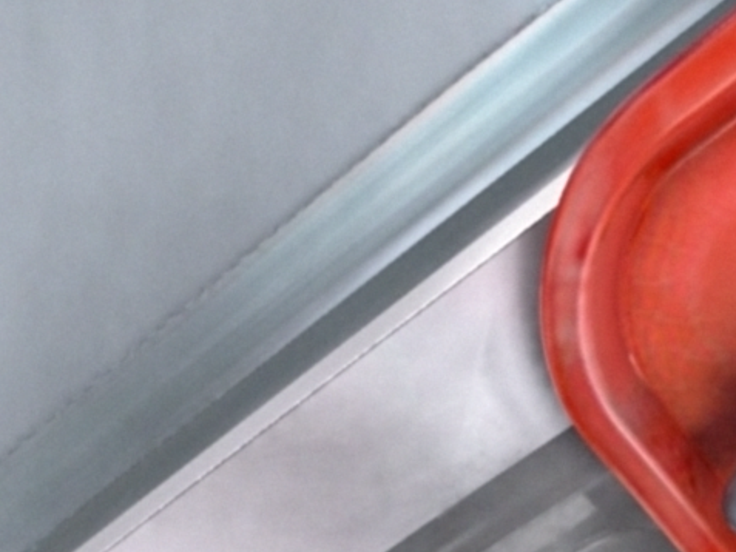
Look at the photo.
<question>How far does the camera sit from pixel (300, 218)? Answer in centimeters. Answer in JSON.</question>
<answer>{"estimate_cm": 18.7}</answer>
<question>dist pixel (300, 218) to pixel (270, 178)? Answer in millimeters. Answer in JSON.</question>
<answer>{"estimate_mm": 11}</answer>
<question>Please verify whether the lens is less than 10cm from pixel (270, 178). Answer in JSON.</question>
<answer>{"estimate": false}</answer>
